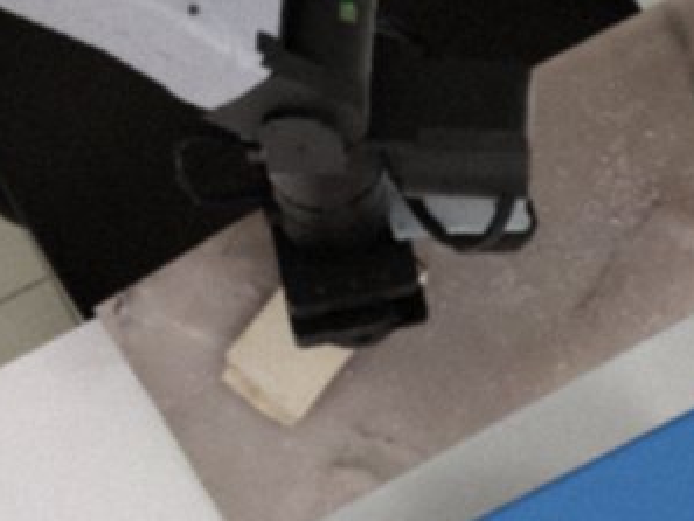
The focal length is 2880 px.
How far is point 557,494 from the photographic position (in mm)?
832

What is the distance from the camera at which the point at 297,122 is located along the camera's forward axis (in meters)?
1.25

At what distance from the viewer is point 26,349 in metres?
2.36

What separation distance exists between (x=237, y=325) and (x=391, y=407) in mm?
94

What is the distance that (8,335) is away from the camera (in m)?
2.37

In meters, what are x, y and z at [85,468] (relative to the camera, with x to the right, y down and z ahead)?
(-0.137, 0.109, 1.501)

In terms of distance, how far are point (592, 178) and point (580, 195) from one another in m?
0.01

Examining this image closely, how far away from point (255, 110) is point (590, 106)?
376 millimetres

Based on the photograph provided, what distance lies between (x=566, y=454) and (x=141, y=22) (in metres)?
0.36

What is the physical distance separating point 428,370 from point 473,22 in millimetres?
491

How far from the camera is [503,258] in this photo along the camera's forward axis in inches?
61.00

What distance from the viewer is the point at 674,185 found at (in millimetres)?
1567

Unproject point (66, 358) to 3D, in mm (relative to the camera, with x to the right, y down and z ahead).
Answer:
(-149, 52, 1526)

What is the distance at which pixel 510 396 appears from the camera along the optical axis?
151.7 cm

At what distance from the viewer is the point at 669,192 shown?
61.64 inches

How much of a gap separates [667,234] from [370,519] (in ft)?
2.21

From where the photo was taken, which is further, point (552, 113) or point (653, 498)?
point (552, 113)

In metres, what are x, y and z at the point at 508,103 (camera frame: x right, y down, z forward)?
(0.072, -0.070, 1.293)

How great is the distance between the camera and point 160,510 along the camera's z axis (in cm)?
149.2
